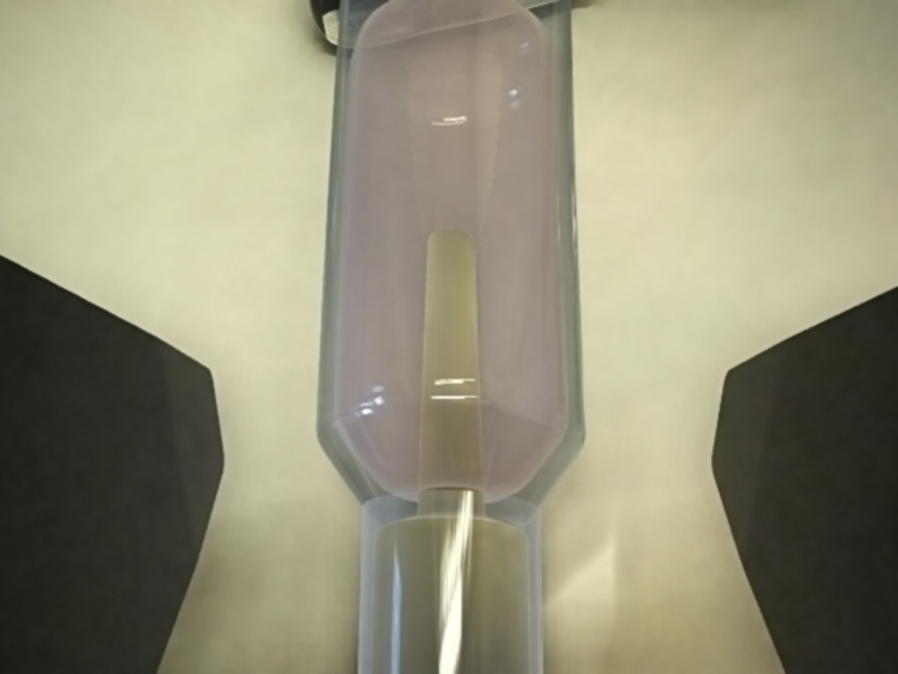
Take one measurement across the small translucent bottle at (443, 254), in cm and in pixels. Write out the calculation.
Actual span ≈ 3.1 cm
Opposite edges: (324, 254), (577, 254)
Span in pixels = 577 − 324 = 253 px
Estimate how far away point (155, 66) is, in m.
0.162
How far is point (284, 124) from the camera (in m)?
0.161
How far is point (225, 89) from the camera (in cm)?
16.2
